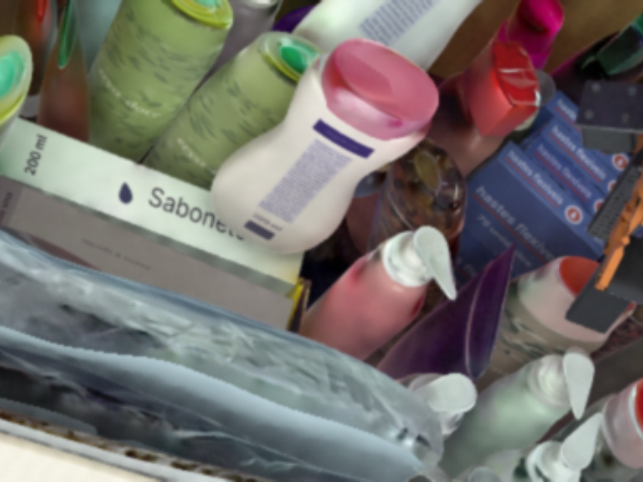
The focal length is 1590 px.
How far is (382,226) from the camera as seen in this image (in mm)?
866

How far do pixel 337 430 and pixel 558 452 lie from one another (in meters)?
0.134

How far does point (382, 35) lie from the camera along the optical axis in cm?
85.0

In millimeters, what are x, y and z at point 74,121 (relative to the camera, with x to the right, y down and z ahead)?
(-135, -66, 870)

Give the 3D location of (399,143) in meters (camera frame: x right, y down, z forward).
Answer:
(0.037, -0.046, 0.748)

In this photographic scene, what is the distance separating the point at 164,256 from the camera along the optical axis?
85.3 centimetres

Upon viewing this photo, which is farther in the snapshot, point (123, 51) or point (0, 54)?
point (123, 51)

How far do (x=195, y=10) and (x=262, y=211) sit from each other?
0.121 m

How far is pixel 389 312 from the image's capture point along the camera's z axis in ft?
2.725

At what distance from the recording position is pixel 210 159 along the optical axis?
2.857 feet

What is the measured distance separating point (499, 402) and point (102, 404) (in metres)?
0.255

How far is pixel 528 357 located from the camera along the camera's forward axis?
86.3 centimetres

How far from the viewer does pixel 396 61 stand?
73.5cm

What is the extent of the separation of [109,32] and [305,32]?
0.105 meters

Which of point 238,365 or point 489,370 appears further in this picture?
point 489,370

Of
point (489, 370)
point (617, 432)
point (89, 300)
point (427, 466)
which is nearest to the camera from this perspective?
point (89, 300)

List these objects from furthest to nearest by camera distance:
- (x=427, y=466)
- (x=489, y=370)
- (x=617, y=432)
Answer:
(x=489, y=370), (x=617, y=432), (x=427, y=466)

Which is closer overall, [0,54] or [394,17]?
[0,54]

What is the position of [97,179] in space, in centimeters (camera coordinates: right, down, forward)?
(-12.1, -3.3, 86.2)

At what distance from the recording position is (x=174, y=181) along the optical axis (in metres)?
0.879

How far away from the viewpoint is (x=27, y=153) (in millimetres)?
852

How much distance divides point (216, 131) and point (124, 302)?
0.580 feet

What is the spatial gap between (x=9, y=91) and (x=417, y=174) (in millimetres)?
214
